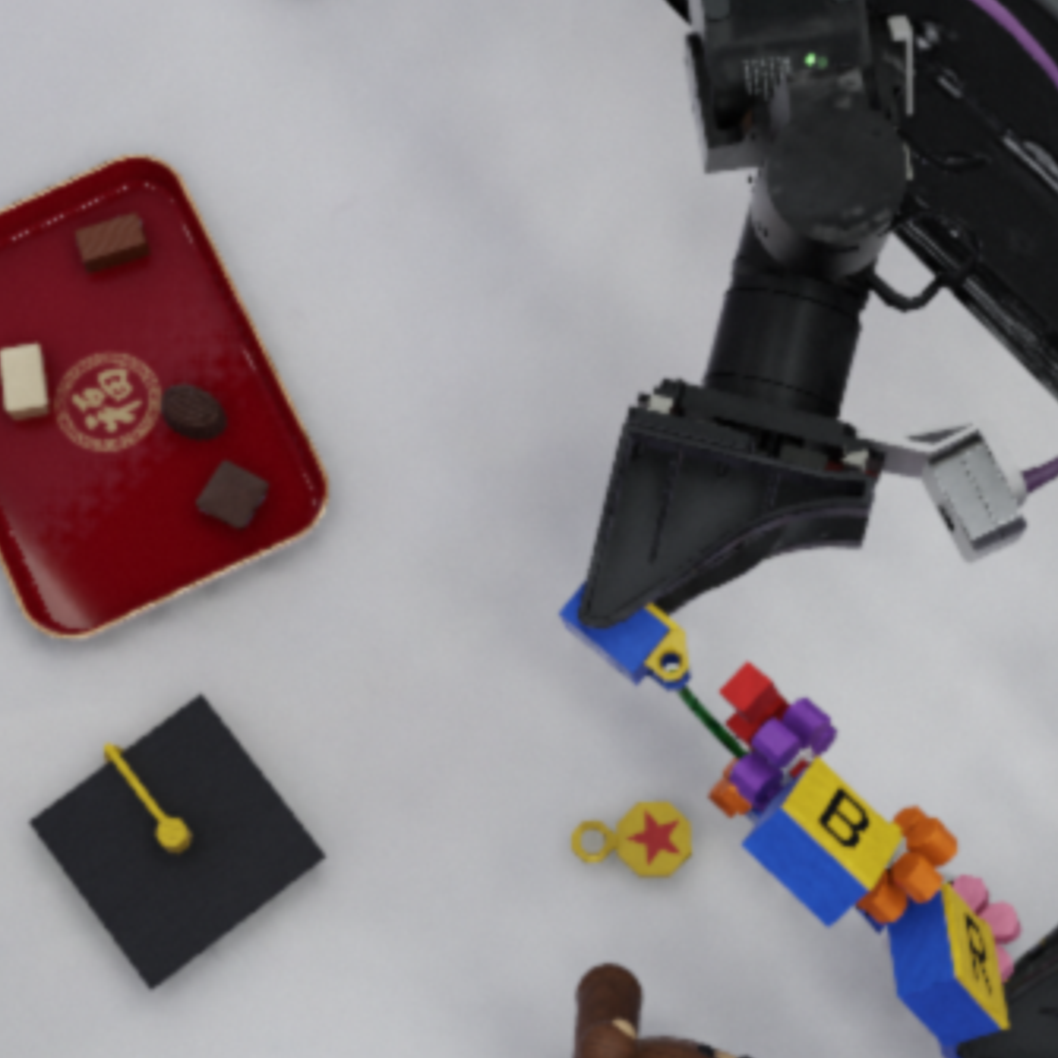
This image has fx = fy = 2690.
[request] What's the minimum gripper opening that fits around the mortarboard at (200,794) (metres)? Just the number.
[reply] 0.10
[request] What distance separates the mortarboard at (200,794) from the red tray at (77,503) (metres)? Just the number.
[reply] 0.18
